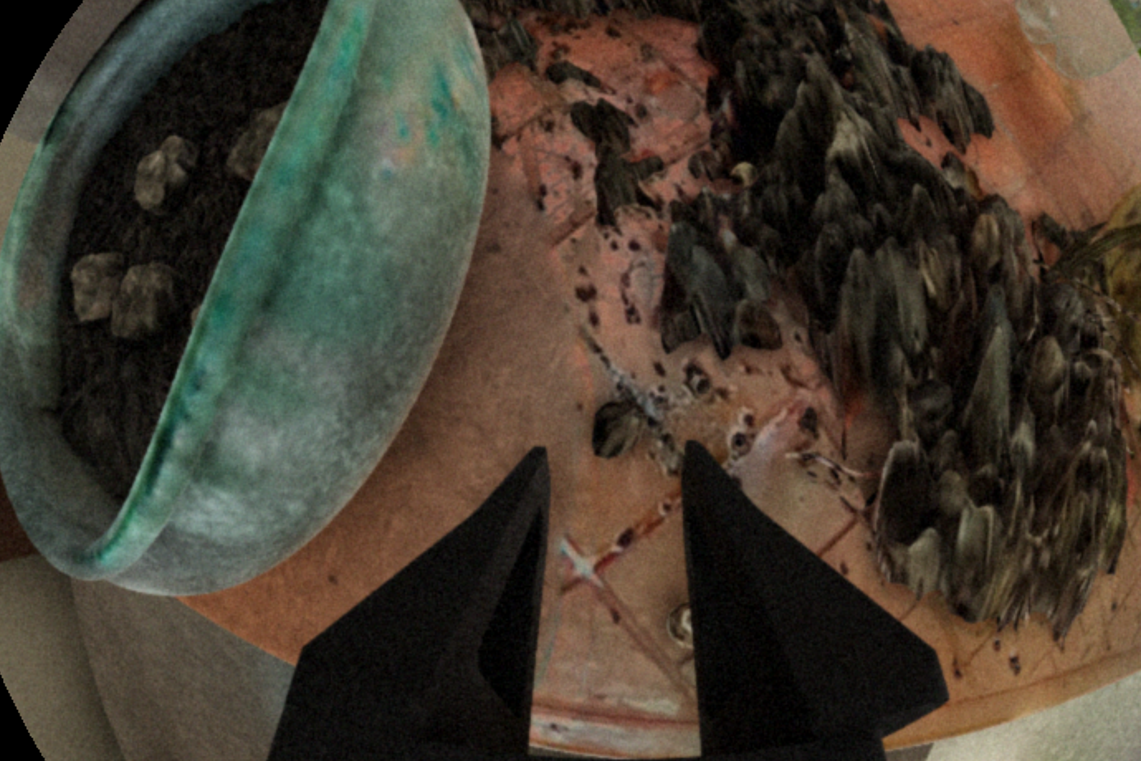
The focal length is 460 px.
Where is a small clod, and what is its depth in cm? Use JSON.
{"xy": [617, 416], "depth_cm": 13.8}
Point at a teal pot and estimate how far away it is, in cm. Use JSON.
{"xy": [316, 338], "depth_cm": 7.0}
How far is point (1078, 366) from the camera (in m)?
0.111
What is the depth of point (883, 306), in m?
0.124
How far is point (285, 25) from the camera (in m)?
0.109
